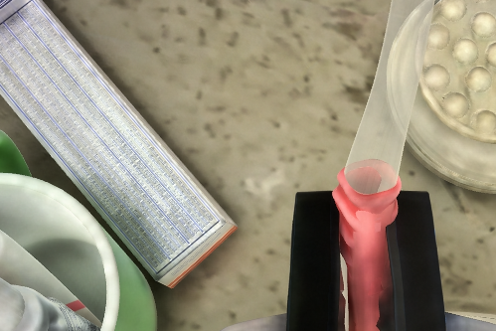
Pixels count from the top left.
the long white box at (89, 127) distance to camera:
333 millimeters
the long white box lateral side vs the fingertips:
Left
